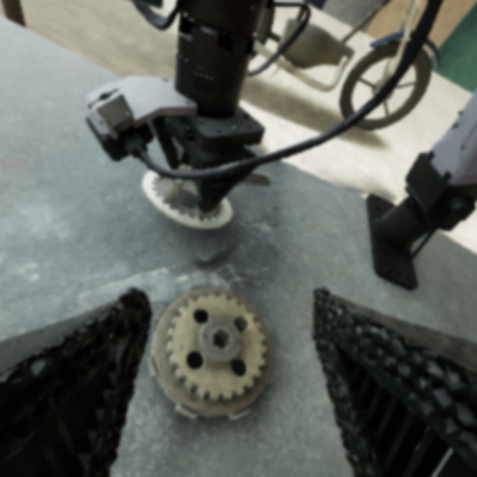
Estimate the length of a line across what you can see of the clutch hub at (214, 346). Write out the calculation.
Real size ≈ 8.8 cm
Edges: (179, 310), (252, 384)
Size in the image = √((252 - 179)² + (384 - 310)²) = 104 px
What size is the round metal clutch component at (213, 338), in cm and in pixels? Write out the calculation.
Real size ≈ 10.8 cm
Edges: (213, 289), (213, 414)
Size in the image = 414 - 289 = 125 px
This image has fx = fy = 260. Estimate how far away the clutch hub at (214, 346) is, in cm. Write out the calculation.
Distance = focal length · real size / size in the image = 260 · 8.8 / 104 = 22.0 cm
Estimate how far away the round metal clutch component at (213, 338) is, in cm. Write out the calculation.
Distance = focal length · real size / size in the image = 260 · 10.8 / 125 = 22.5 cm
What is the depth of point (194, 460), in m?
0.197
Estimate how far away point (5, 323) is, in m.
0.206
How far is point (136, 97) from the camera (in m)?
0.196
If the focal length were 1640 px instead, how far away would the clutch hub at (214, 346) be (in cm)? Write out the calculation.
Distance = focal length · real size / size in the image = 1640 · 8.8 / 104 = 138.8 cm
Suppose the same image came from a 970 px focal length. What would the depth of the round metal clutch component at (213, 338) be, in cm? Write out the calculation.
Distance = focal length · real size / size in the image = 970 · 10.8 / 125 = 83.8 cm
